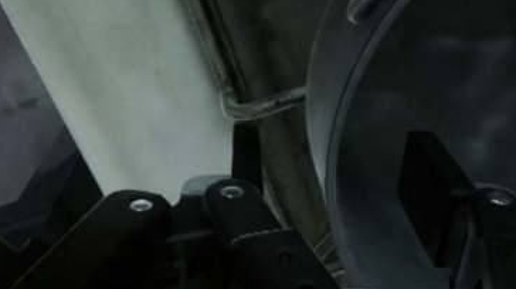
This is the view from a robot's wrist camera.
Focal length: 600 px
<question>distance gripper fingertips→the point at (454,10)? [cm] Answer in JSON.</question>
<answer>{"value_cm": 9.9}</answer>
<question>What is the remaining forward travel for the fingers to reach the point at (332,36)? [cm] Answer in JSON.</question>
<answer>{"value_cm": 3.1}</answer>
